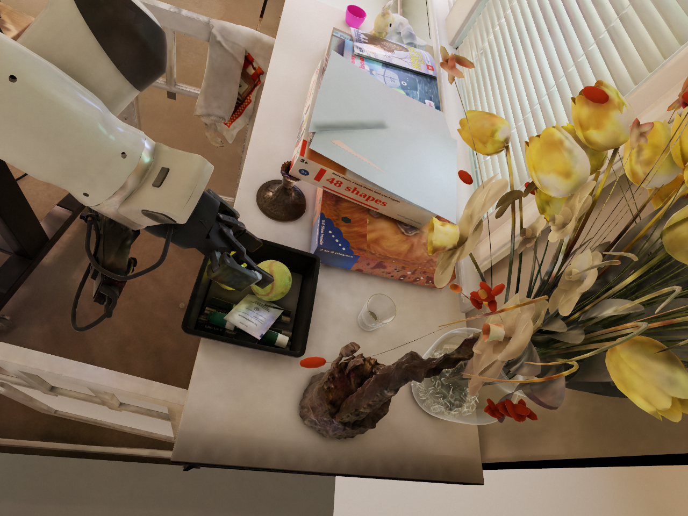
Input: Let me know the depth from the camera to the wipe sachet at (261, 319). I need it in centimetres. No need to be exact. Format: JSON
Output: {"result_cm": 58}
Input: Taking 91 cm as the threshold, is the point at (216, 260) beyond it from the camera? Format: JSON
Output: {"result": false}
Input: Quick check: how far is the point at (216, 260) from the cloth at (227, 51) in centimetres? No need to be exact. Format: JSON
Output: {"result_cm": 91}
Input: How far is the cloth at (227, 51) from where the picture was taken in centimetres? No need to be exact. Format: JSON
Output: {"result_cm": 110}
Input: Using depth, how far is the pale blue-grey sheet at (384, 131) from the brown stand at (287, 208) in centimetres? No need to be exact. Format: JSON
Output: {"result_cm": 22}
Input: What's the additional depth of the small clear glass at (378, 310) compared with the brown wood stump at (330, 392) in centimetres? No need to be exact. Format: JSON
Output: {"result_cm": 15}
